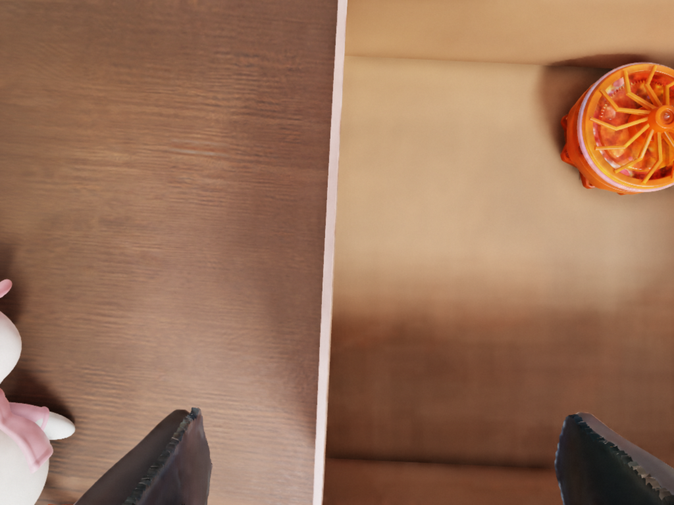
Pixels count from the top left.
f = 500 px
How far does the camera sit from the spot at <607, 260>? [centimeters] The camera is 22.1 cm from the spot at <607, 260>.
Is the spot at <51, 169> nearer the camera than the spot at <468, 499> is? No
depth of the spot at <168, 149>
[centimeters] Estimated at 22.4 cm.
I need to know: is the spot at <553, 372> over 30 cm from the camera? No
